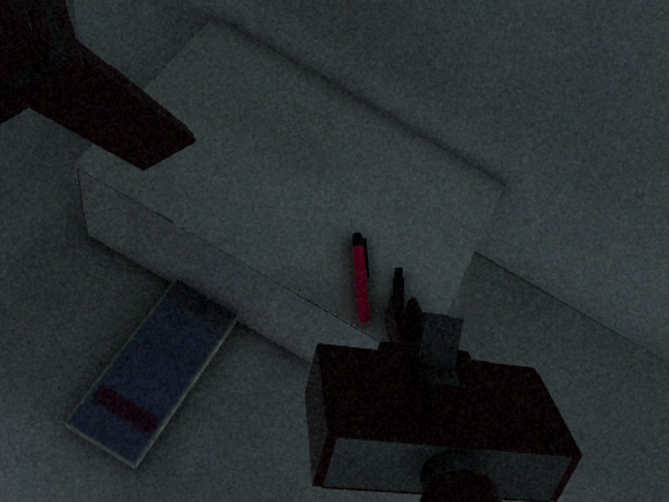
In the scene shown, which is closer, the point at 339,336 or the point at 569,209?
the point at 339,336

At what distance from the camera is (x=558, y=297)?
2.461ft

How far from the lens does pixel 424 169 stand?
24.89 inches

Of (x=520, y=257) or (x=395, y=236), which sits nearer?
(x=395, y=236)

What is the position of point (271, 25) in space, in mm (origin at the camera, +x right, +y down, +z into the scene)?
(-59, -212, 631)

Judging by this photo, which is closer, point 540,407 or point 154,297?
point 540,407

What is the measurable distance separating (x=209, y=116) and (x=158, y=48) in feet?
0.61

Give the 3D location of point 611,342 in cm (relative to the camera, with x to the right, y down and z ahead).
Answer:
(31.3, 10.3, 74.5)

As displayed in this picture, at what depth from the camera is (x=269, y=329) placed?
0.63 m

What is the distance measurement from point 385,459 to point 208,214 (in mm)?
263

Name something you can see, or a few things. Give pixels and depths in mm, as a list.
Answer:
- flat rectangular box (144, 378): 587 mm
- pink pen barrel (358, 247): 566 mm

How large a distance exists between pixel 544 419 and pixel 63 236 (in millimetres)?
470

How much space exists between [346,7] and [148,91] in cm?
18.9

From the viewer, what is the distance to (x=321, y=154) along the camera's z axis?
0.61 meters

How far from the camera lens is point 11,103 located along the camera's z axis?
155 mm

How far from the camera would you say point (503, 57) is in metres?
0.54

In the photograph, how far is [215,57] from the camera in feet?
2.07

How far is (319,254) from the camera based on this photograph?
56.5cm
